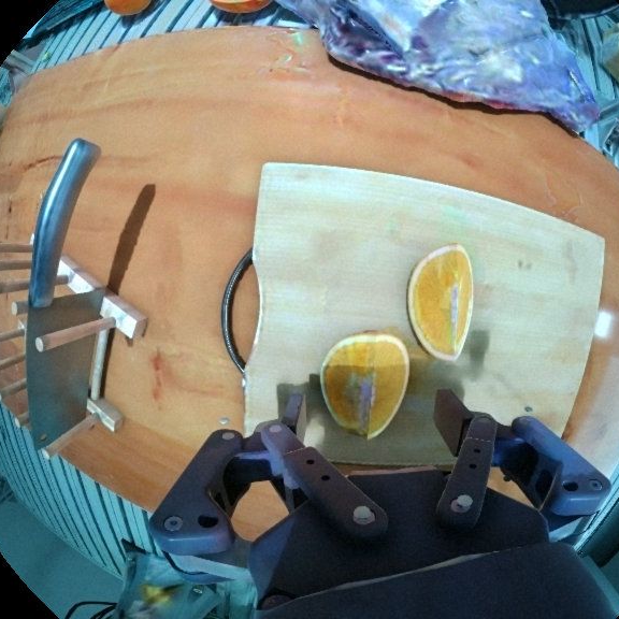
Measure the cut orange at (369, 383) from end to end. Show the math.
Physical span ≈ 6.4 cm
Endpoints: (321, 364), (403, 397)
Span in the image = √((403 - 321)² + (397 - 364)²) = 88 px
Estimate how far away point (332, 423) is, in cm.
21.9
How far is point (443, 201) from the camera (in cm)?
19.4
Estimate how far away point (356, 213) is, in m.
0.20
